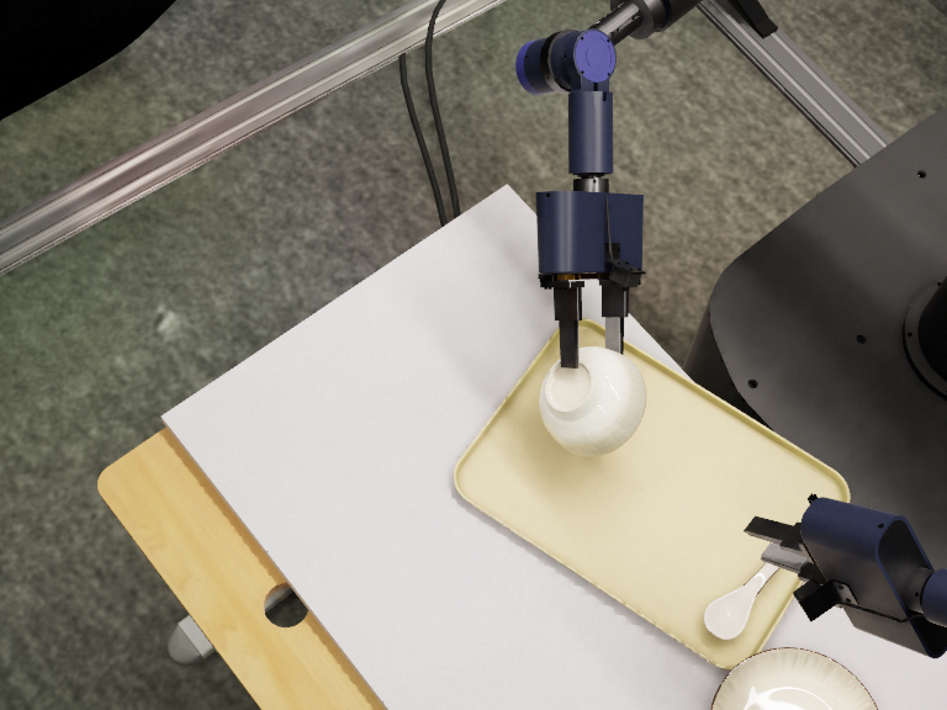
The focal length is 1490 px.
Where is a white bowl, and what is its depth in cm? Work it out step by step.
Location: (604, 392)
Edges: (554, 438), (632, 361)
Size in the image = sqrt((632 - 554)^2 + (438 - 361)^2) = 110 px
Physical size: about 11.5 cm
Depth = focal length * physical size / size in the image = 1490 * 11.5 / 110 = 155.8 cm
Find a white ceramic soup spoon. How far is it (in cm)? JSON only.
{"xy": [728, 616], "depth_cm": 156.7}
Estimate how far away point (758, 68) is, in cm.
262.4
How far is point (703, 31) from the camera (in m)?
2.659
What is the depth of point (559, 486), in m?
1.625
